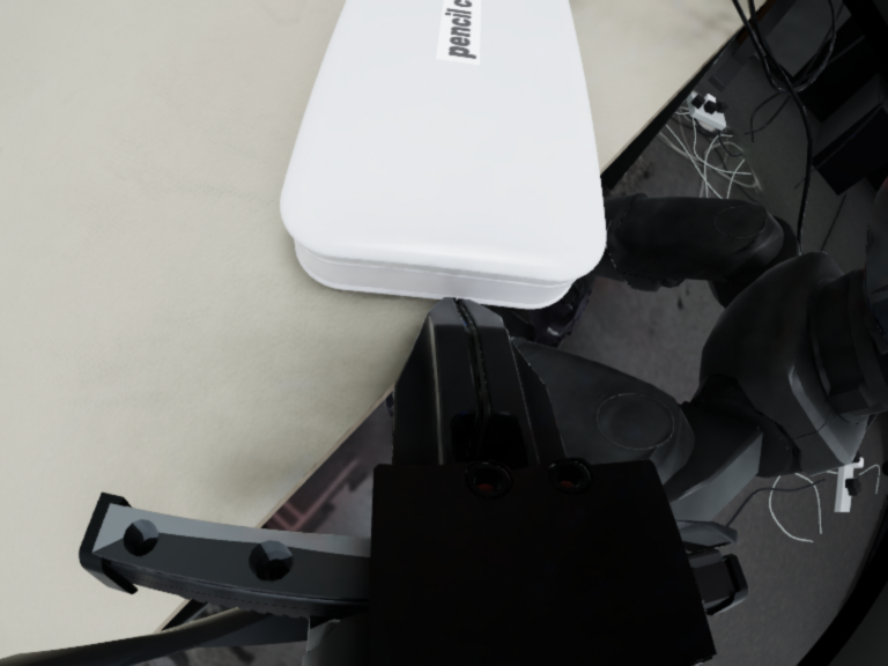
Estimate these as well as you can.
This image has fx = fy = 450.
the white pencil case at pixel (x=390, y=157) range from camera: 0.112m
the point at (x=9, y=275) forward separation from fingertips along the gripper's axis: 0.005m
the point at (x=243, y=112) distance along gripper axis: 0.063m
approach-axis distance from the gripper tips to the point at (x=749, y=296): 0.102m
